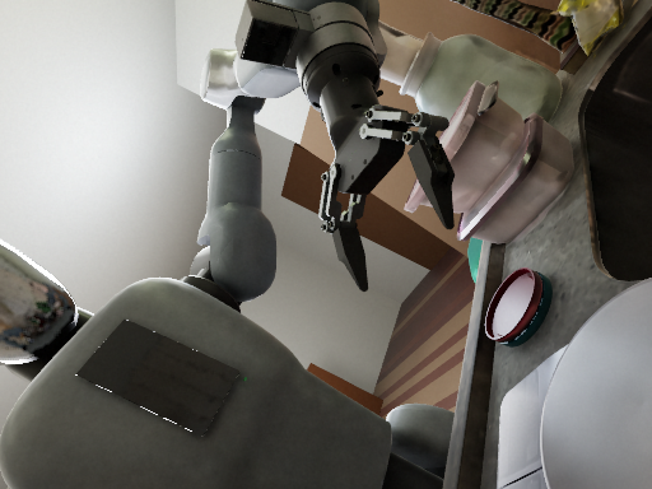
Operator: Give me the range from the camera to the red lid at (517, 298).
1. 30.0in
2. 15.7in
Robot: 2
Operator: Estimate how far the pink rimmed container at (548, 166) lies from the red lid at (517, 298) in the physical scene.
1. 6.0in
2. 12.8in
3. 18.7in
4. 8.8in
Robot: 1
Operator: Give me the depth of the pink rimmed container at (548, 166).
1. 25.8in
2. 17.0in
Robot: 2
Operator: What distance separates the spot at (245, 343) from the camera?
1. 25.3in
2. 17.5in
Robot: 2
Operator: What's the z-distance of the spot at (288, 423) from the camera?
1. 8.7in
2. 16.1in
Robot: 2
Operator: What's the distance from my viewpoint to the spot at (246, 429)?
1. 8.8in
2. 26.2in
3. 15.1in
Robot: 3
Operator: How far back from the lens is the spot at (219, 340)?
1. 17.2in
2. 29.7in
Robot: 1
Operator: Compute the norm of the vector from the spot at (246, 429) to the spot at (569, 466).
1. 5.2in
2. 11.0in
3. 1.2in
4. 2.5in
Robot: 2
